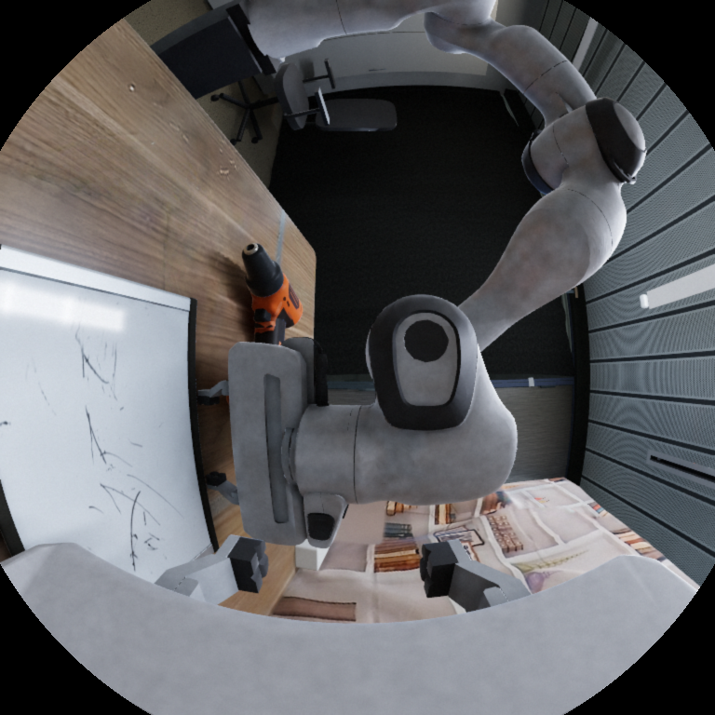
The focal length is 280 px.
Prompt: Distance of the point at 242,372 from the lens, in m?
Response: It's roughly 0.24 m from the lens.

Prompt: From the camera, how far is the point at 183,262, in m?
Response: Estimated at 0.24 m.

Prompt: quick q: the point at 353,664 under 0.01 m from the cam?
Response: No.

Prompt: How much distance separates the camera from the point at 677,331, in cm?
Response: 74 cm or so.

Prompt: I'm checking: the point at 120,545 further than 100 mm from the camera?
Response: Yes.

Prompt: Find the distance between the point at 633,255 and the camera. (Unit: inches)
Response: 39 in.

